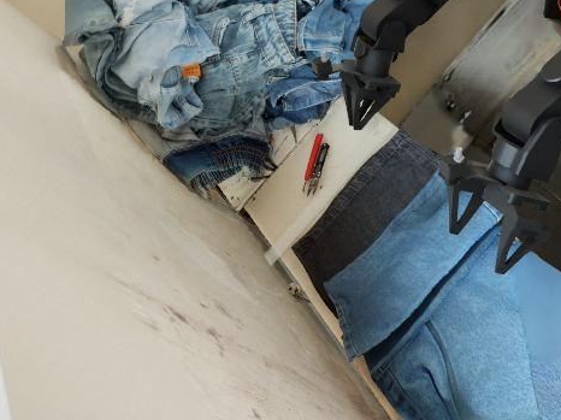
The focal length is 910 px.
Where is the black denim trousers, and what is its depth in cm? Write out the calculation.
Pixel: (393, 165)
Edge pixels: (313, 285), (411, 137)
Apparent span = sqrt((411 - 313)^2 + (285 - 137)^2) = 178 px
True span: about 28.3 cm
Distance from the camera = focal length * true span / apparent span = 910 * 28.3 / 178 = 144.7 cm
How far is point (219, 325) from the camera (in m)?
1.060
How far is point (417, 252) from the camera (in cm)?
129.5
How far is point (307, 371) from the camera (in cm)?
116.7
